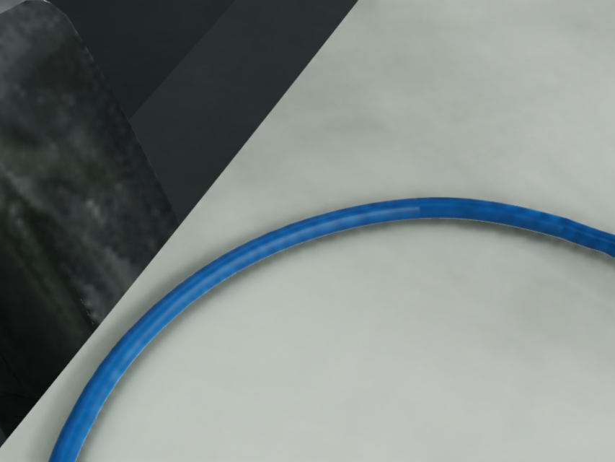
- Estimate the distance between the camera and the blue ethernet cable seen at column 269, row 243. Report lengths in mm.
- approx. 355 millimeters
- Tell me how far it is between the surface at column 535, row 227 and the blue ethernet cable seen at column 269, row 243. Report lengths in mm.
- approx. 68 millimeters
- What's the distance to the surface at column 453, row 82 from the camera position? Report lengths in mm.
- approx. 417 millimeters
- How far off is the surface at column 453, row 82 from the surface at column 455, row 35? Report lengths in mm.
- approx. 22 millimeters
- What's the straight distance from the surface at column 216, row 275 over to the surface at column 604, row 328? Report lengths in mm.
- approx. 95 millimeters
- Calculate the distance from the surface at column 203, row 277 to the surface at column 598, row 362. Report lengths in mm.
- approx. 95 millimeters
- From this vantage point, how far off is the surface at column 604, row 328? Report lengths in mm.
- approx. 360 millimeters
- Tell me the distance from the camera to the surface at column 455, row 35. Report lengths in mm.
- approx. 433 millimeters
